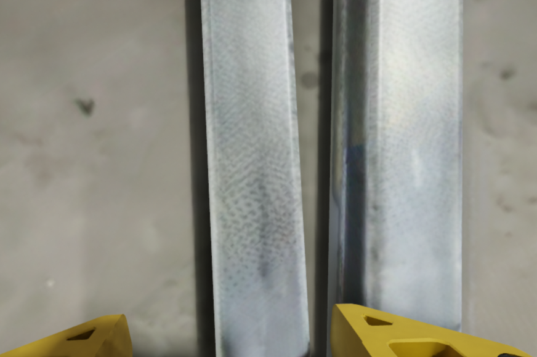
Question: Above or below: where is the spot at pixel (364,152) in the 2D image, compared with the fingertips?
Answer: above

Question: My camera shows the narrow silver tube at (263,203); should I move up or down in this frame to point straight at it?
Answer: up

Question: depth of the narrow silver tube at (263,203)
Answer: 4 inches

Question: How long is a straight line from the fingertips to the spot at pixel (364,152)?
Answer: 2 inches

